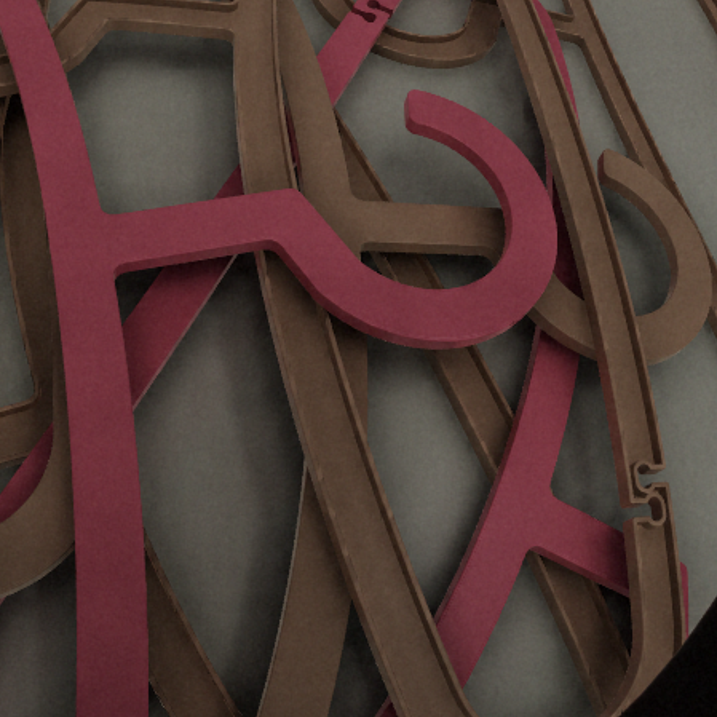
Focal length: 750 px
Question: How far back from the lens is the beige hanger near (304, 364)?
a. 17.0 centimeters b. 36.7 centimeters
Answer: a

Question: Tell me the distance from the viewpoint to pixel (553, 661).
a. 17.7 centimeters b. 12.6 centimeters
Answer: a

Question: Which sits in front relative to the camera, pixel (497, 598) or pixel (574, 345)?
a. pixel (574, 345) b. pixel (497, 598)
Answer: b

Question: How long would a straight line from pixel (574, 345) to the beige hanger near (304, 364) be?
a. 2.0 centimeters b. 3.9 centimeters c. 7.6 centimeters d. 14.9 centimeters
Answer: c

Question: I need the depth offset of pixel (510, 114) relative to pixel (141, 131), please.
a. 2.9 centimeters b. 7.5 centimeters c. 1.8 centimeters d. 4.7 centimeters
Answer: d

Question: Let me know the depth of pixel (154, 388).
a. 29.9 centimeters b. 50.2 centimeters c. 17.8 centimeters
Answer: c

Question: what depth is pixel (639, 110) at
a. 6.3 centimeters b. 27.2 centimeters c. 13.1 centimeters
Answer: b

